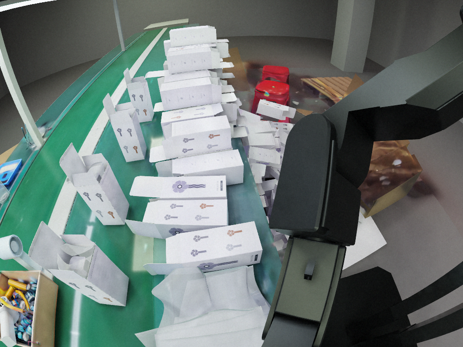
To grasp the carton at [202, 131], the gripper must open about 104 mm.
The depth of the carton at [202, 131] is 607 mm.
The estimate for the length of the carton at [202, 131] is 193 mm.
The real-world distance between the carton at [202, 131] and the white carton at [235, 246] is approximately 322 mm.
